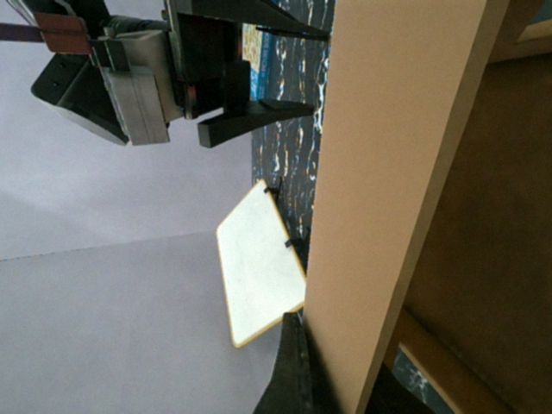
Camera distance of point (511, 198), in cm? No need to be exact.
12 cm

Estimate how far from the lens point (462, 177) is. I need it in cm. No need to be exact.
14 cm

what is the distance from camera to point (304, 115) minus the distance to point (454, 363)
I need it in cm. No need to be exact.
7 cm

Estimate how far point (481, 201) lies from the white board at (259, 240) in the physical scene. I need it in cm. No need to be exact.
36 cm

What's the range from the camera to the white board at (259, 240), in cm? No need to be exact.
45 cm

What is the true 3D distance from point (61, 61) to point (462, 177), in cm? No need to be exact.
33 cm

